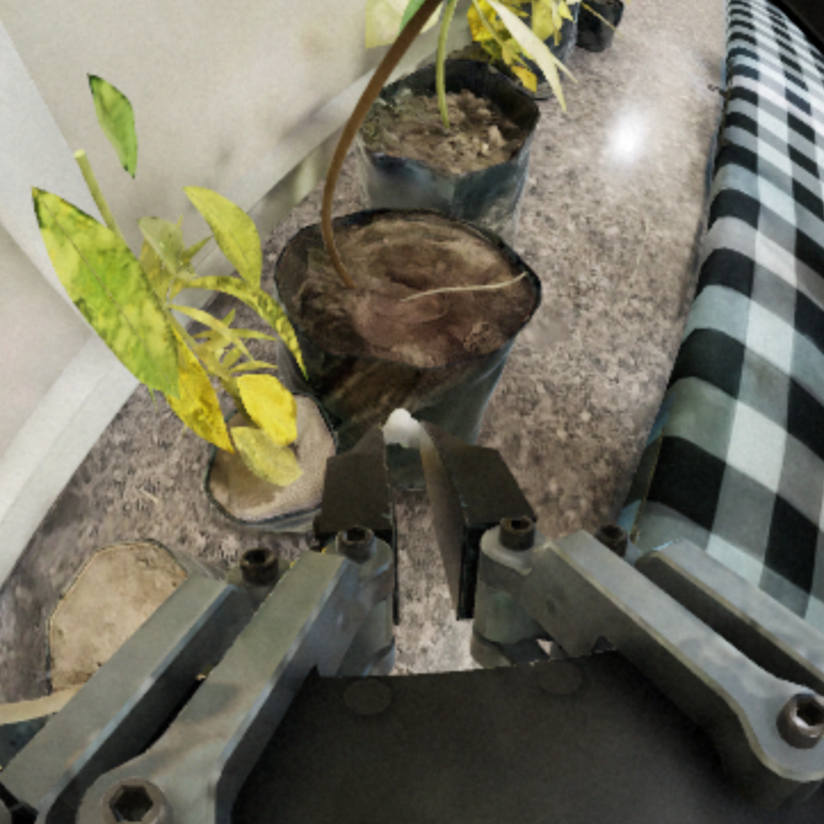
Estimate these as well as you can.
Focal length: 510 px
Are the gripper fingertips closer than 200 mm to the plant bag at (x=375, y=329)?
yes
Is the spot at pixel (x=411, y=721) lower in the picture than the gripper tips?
yes
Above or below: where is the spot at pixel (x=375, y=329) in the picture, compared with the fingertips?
above
